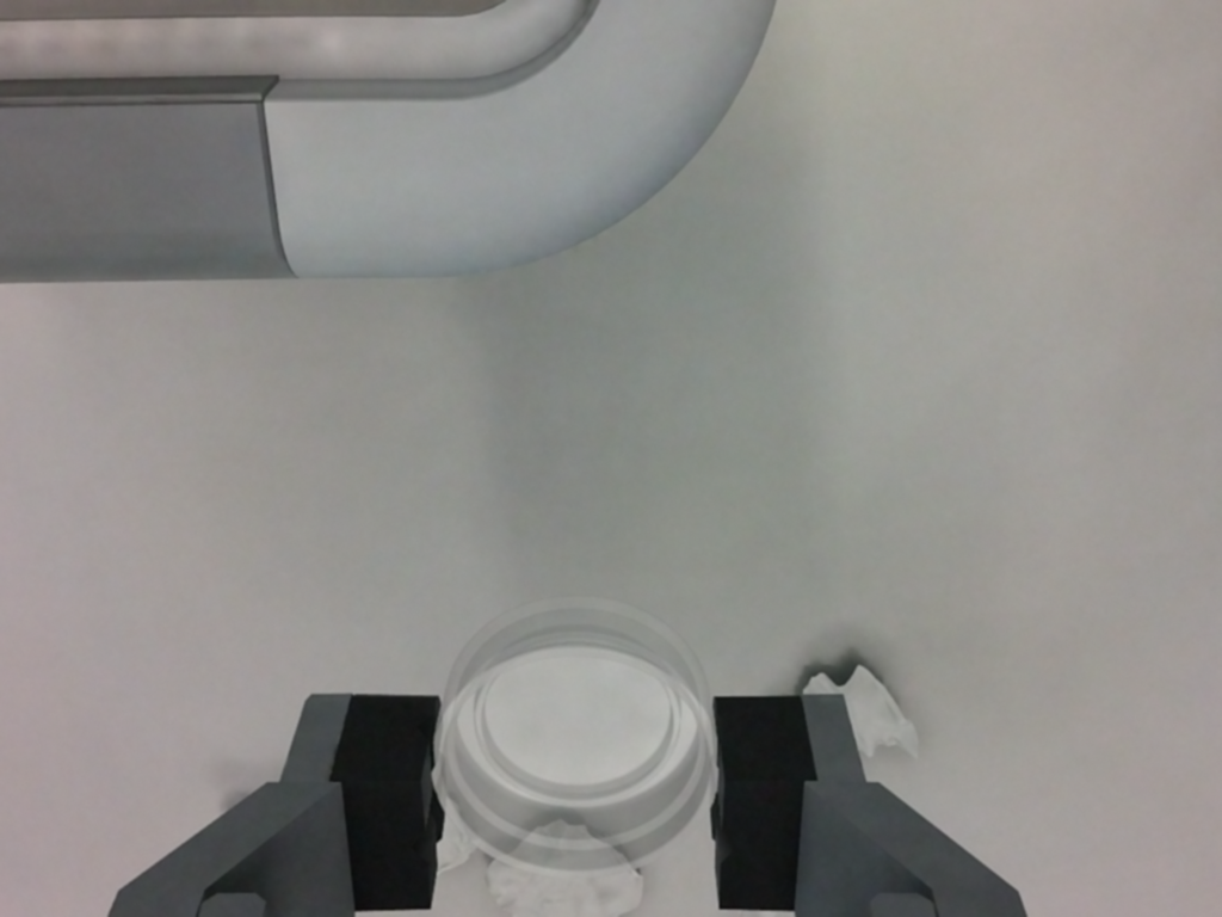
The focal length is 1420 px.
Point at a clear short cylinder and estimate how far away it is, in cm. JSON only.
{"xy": [584, 688], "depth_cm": 16.5}
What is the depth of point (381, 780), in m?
0.14
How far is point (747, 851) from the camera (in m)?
0.15
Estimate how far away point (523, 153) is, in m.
0.15
